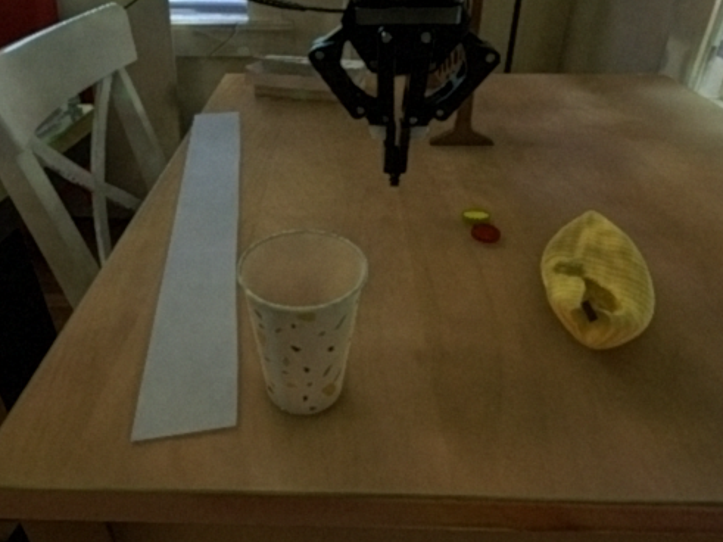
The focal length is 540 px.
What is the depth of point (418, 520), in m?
0.35
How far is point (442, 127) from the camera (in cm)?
86.2
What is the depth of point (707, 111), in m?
0.92
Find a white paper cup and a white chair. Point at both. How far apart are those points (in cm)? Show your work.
White paper cup: pixel (311, 314), depth ≈ 33.0 cm
White chair: pixel (36, 78), depth ≈ 70.7 cm
Offset in the image plane ≈ 43.7 cm
Depth offset = 70.7 - 33.0 = 37.7 cm
Distance = sqrt(offset in the image plane^2 + depth offset^2) = sqrt(43.7^2 + 37.7^2) = 57.7 cm
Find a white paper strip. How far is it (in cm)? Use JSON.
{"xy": [175, 391], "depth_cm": 40.9}
